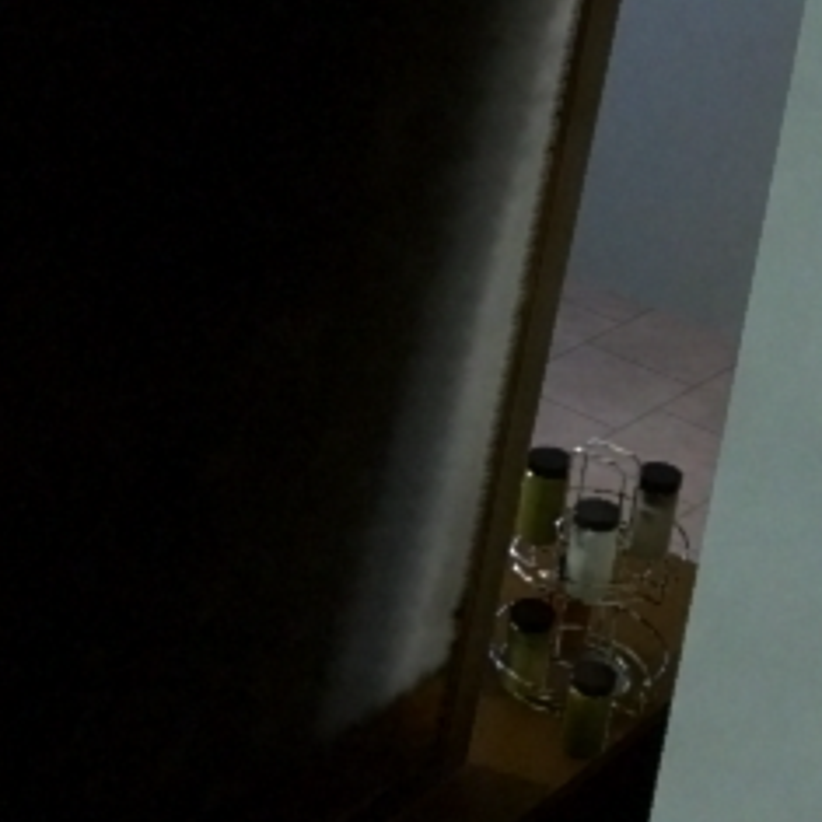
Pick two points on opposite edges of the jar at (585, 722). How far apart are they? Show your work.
Actual span ≈ 9.4 cm
Edge pixels: (580, 758), (596, 661)
Span in pixels = sqrt((596 - 580)^2 + (758 - 661)^2) = 98 px
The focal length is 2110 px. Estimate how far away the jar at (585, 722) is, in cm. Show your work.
Distance = focal length * actual span / span in pixels = 2110 * 9.4 / 98 = 202.4 cm
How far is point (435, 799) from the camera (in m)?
1.914
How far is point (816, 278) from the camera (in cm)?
152.4
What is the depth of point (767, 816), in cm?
175.4
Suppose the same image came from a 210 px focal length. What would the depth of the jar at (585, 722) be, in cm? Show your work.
Distance = focal length * actual span / span in pixels = 210 * 9.4 / 98 = 20.1 cm
